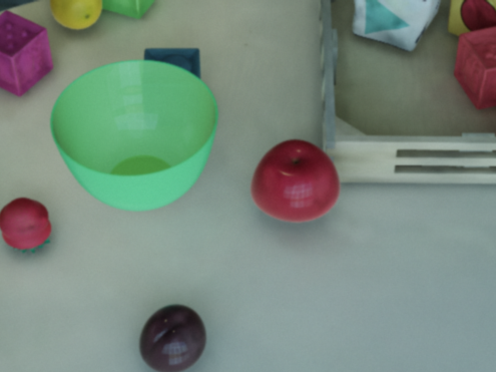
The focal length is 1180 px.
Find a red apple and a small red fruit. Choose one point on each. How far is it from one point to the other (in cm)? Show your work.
Red apple: at (299, 191), depth ≈ 103.2 cm
Small red fruit: at (17, 216), depth ≈ 104.8 cm
Difference in the image plane ≈ 24.9 cm
Depth difference = 104.8 − 103.2 = 1.6 cm
Distance = √(difference in the image plane² + depth difference²) = √(24.9² + 1.6²) = 25.0 cm
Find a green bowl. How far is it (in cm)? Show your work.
Location: (133, 116)
Opposite edges: (54, 106), (208, 157)
Size in pixels = √((208 − 54)² + (157 − 106)²) = 162 px
Physical size ≈ 15.4 cm
Distance from the camera = focal length × physical size / size in pixels = 1180 × 15.4 / 162 = 112.2 cm
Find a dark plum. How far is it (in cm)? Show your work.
Location: (186, 337)
Opposite edges: (147, 365), (198, 314)
Size in pixels = √((198 − 147)² + (365 − 314)²) = 72 px
Physical size ≈ 5.9 cm
Distance from the camera = focal length × physical size / size in pixels = 1180 × 5.9 / 72 = 96.7 cm
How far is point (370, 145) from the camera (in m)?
1.09
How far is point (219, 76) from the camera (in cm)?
123.1
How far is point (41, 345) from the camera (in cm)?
100.9
